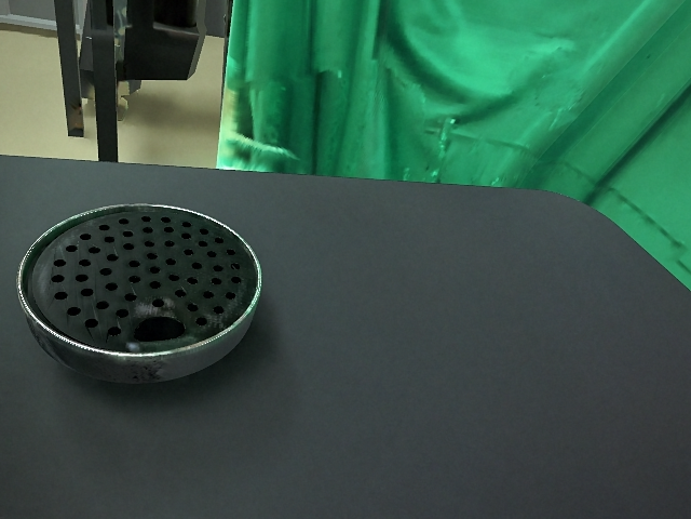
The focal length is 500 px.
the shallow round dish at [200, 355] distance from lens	18 cm
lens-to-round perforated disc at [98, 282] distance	19 cm
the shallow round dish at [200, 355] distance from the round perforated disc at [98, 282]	5 cm
